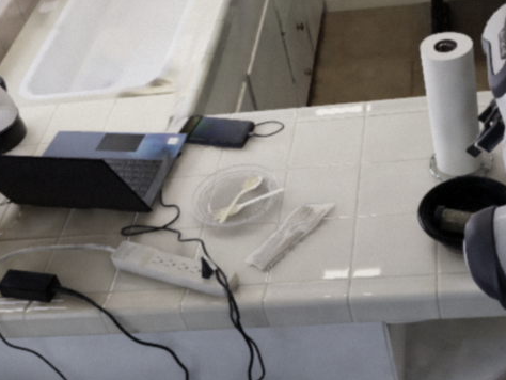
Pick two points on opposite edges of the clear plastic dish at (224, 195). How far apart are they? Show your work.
Physical span ≈ 18.1 cm
Edges: (192, 195), (278, 195)
Span in pixels = 278 − 192 = 86 px
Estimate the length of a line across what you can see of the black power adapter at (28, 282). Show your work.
Physical span ≈ 5.4 cm
Edges: (27, 299), (30, 271)
Span in pixels = √((30 − 27)² + (299 − 271)²) = 28 px
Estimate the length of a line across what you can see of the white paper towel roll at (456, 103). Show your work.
Physical span ≈ 9.0 cm
Edges: (428, 106), (477, 101)
Span in pixels = √((477 − 428)² + (106 − 101)²) = 49 px
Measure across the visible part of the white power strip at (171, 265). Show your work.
Physical span ≈ 5.1 cm
Edges: (167, 281), (174, 255)
Span in pixels = √((174 − 167)² + (281 − 255)²) = 27 px
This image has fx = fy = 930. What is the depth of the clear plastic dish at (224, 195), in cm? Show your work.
Distance from the camera = focal length × physical span ÷ span in pixels = 930 × 18.1 ÷ 86 = 195.7 cm
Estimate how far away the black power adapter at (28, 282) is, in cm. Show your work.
Distance from the camera = focal length × physical span ÷ span in pixels = 930 × 5.4 ÷ 28 = 179.4 cm
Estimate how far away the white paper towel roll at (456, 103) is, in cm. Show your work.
Distance from the camera = focal length × physical span ÷ span in pixels = 930 × 9.0 ÷ 49 = 170.8 cm
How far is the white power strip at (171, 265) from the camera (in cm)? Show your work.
Distance from the camera = focal length × physical span ÷ span in pixels = 930 × 5.1 ÷ 27 = 175.7 cm
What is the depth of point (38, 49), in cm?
249.3
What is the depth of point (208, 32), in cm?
240.3
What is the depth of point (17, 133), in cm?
215.5
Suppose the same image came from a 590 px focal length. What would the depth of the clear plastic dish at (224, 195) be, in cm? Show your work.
Distance from the camera = focal length × physical span ÷ span in pixels = 590 × 18.1 ÷ 86 = 124.2 cm
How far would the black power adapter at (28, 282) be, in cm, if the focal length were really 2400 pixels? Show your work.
Distance from the camera = focal length × physical span ÷ span in pixels = 2400 × 5.4 ÷ 28 = 462.9 cm
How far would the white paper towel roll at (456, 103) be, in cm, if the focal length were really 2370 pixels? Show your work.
Distance from the camera = focal length × physical span ÷ span in pixels = 2370 × 9.0 ÷ 49 = 435.3 cm
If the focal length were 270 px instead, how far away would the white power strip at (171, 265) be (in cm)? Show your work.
Distance from the camera = focal length × physical span ÷ span in pixels = 270 × 5.1 ÷ 27 = 51.0 cm
